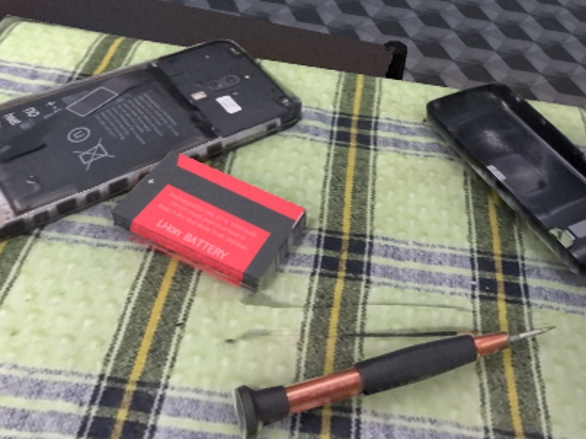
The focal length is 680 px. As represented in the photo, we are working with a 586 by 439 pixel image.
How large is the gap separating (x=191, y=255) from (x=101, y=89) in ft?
0.38

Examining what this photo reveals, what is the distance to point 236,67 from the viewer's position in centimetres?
37.2

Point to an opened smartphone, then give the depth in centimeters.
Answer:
(38, 157), 31.6 centimeters

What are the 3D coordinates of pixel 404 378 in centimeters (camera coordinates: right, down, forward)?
(4.0, 5.8, 24.4)

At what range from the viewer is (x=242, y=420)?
0.762 ft

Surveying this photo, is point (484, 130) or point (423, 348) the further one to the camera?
point (484, 130)

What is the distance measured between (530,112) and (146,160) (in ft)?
0.65

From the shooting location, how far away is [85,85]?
35.4 centimetres

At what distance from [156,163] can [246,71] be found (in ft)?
0.28

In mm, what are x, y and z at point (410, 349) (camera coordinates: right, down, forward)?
(44, 48, 249)

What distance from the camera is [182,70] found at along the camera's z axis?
0.36m

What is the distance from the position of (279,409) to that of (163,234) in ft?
0.30

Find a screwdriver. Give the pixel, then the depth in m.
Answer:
(406,371), 0.244 m

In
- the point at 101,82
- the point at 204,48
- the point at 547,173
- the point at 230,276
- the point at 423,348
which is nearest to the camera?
the point at 423,348

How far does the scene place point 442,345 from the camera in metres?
0.25

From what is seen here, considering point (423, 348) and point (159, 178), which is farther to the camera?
point (159, 178)

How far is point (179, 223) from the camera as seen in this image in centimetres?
28.9

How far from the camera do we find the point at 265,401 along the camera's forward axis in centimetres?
23.4

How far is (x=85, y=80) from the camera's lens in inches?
13.96
